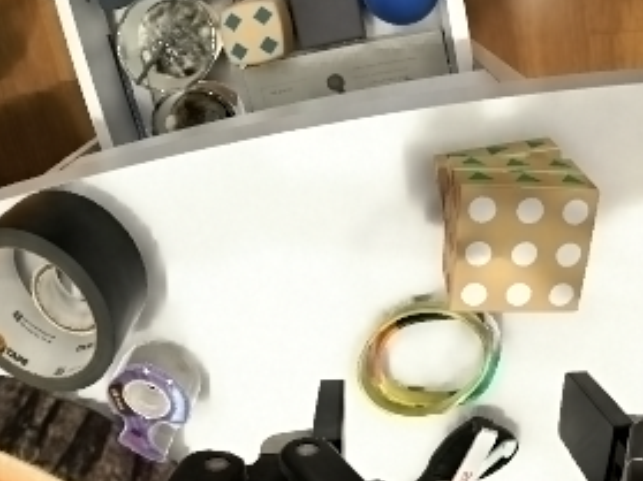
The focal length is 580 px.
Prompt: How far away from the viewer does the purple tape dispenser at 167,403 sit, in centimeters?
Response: 32.5 centimeters.

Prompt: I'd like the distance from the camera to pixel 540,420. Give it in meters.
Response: 0.329 meters.

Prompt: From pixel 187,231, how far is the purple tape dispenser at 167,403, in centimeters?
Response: 10.9 centimeters.

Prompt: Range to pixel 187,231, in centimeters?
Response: 29.1 centimeters.

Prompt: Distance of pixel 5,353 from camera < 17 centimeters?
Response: Nope.

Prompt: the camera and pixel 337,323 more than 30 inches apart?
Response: Nope.

